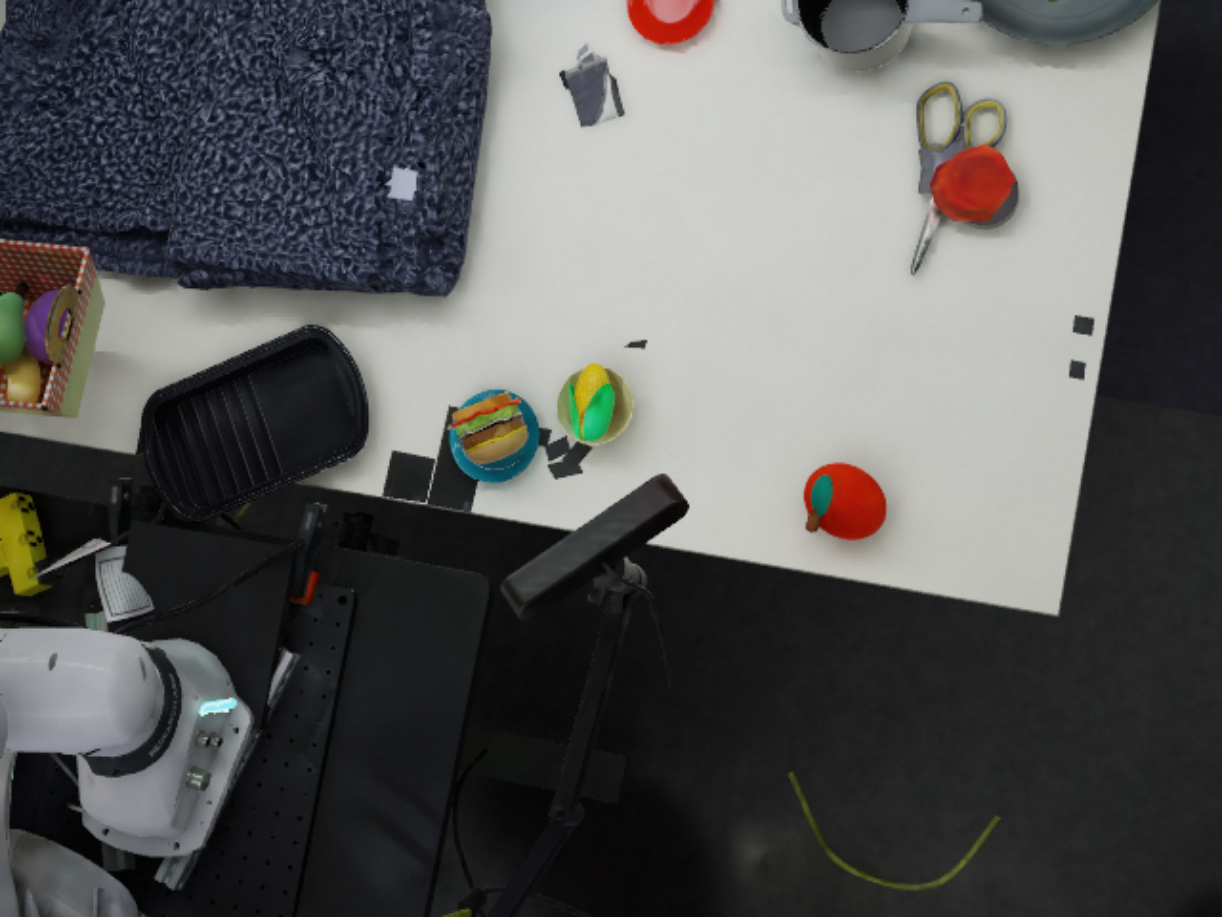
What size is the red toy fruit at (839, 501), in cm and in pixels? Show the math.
True span ≈ 8.1 cm
Endpoints: (804, 501), (885, 501)
Apparent span = 885 − 804 = 81 px
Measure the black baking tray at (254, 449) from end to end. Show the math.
True span ≈ 26.0 cm
Endpoints: (147, 469), (362, 377)
Apparent span = √((362 − 147)² + (469 − 377)²) = 234 px
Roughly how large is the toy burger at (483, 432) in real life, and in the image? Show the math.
True span ≈ 6.8 cm
Endpoints: (460, 441), (522, 418)
Apparent span = √((522 − 460)² + (441 − 418)²) = 66 px
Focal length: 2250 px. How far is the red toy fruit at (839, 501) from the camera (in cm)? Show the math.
Depth = focal length × true span / apparent span = 2250 × 8.1 / 81 = 225.0 cm
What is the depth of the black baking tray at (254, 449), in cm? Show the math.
Depth = focal length × true span / apparent span = 2250 × 26.0 / 234 = 250.0 cm
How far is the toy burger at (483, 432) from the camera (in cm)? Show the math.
Depth = focal length × true span / apparent span = 2250 × 6.8 / 66 = 231.8 cm
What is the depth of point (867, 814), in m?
3.001
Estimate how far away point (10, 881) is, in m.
2.247
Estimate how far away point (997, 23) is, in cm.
228.3
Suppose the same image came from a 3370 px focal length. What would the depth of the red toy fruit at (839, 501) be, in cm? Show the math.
Depth = focal length × true span / apparent span = 3370 × 8.1 / 81 = 337.0 cm
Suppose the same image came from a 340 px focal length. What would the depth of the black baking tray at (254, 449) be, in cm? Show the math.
Depth = focal length × true span / apparent span = 340 × 26.0 / 234 = 37.8 cm
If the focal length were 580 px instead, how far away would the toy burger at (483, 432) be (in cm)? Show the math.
Depth = focal length × true span / apparent span = 580 × 6.8 / 66 = 59.8 cm
